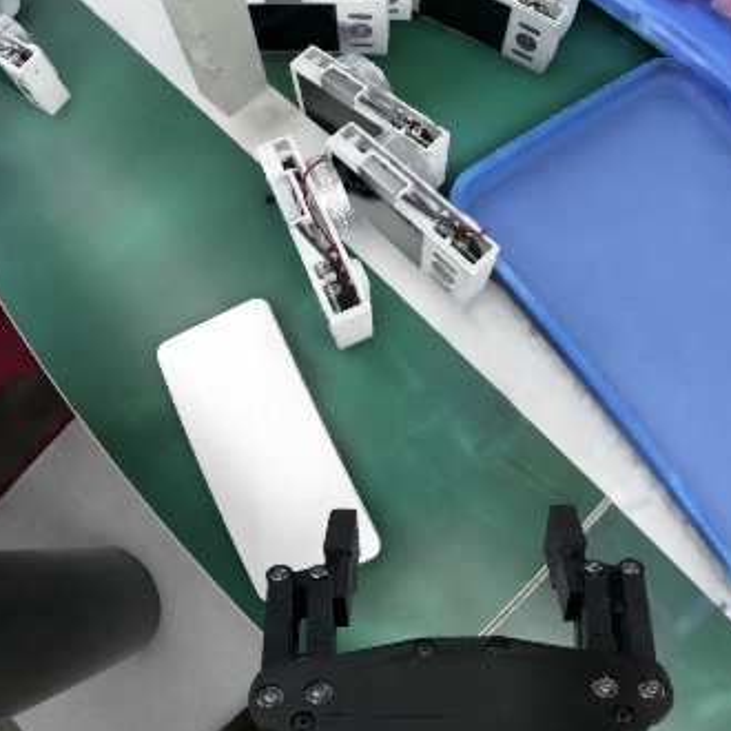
Let me check the distance from pixel column 149, row 526 to pixel column 162, row 481. I need it in centimeters. Number only.
=> 51.7
Which is farther from the spot the photo was taken from, the blue tray at column 663, row 291 or pixel column 366, row 729?
=> blue tray at column 663, row 291
How far does the camera sit from pixel column 162, row 481? I need it in centimeters. Number only.
=> 36.0
Report the depth value at pixel column 149, row 526. I need it in centimeters. Number only.
=> 81.9
Could you tell me how far apart the blue tray at column 663, row 291 and pixel column 76, row 426 really are? I need it in centimeters. Number only.
=> 80.1
